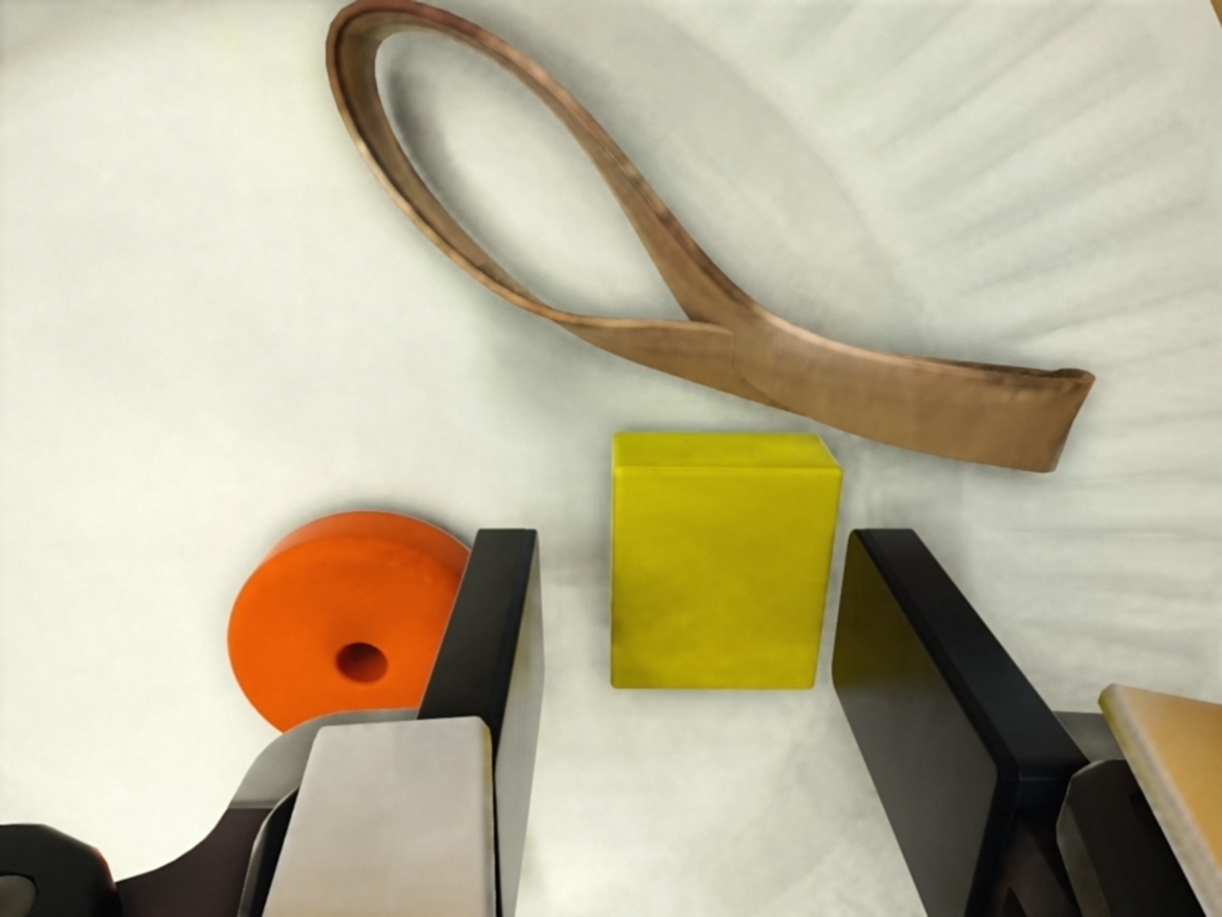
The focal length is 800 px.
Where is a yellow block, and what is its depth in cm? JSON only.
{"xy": [753, 546], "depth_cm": 9.6}
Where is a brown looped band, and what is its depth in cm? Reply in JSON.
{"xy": [726, 321], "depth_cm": 8.3}
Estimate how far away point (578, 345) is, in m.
0.100
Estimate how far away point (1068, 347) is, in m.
0.087
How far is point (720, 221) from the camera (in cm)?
9.4
